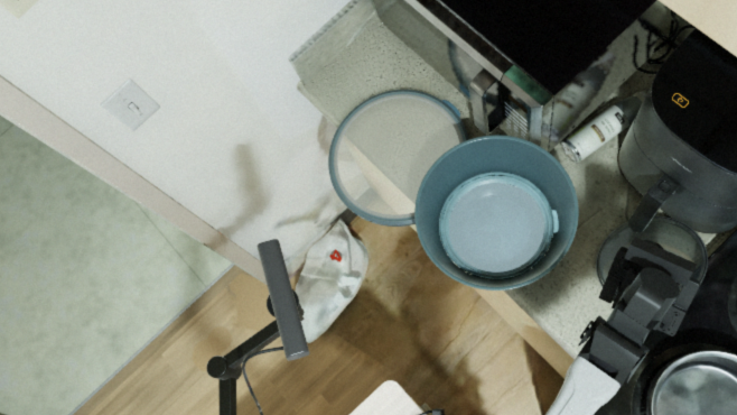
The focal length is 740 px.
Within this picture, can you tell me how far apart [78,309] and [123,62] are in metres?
1.528

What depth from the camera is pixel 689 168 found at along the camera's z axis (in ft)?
3.911

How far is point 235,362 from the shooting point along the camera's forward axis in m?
1.145

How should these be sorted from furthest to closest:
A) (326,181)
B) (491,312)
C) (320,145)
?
(491,312) > (326,181) > (320,145)

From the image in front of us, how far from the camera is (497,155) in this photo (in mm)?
1425

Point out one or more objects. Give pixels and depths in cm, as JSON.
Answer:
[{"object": "blue round container", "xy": [521, 221], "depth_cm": 141.8}, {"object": "air fryer", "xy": [653, 180], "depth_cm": 132.1}, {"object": "blue bowl", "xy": [495, 149], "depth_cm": 141.3}, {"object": "saucepan", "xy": [722, 404], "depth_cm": 122.4}, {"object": "white plastic bag", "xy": [322, 288], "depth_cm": 219.9}]

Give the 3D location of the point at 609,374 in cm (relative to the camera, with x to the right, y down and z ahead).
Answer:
(31.9, 22.0, 96.5)

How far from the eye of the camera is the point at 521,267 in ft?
4.521

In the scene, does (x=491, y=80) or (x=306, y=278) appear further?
(x=306, y=278)

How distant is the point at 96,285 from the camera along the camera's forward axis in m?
2.539

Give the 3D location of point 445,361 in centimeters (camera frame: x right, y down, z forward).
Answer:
(23.5, 47.1, 224.1)

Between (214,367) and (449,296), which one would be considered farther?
(449,296)

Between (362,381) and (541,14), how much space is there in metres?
1.364

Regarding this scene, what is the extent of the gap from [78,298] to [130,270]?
0.201 m

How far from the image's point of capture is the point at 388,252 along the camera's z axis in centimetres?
238.1

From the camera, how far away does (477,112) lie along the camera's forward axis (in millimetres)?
1376

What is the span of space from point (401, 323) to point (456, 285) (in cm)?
20.9

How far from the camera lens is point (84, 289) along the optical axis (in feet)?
8.343
